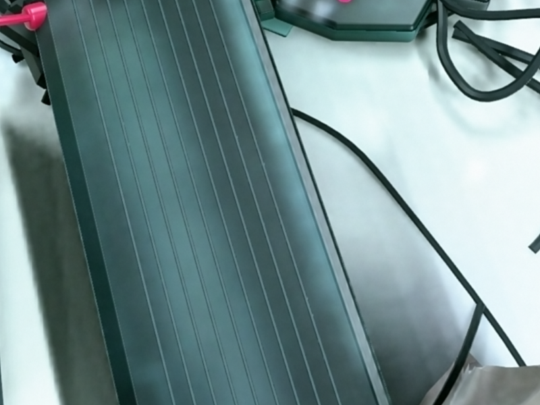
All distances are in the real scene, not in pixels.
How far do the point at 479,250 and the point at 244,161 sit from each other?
0.125 m

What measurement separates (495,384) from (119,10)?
0.740 ft

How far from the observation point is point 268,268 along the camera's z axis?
0.560 meters

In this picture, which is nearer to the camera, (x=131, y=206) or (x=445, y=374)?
(x=131, y=206)

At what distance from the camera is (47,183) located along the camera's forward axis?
631 mm

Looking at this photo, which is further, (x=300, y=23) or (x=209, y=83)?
(x=300, y=23)

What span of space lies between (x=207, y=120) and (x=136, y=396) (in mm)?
121

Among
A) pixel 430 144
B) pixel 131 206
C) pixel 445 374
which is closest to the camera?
pixel 131 206

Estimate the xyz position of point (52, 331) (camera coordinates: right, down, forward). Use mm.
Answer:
(-95, 56, 606)

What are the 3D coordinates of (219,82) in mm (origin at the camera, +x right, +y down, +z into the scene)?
(-22, -51, 589)

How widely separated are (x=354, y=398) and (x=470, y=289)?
0.342 ft

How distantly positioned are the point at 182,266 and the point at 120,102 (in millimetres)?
78

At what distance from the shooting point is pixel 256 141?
0.580 metres

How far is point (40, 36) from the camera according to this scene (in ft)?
1.964

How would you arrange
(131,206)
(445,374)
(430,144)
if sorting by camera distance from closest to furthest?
(131,206), (445,374), (430,144)

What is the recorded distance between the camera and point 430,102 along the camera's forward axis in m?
0.657

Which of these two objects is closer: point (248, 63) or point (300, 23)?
point (248, 63)

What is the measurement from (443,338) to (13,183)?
0.675 feet

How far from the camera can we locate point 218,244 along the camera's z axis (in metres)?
0.563

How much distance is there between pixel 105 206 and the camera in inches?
22.29

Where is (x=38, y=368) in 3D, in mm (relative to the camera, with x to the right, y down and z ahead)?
(-100, 72, 599)

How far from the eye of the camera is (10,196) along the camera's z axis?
0.628 m

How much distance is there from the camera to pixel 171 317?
0.550m
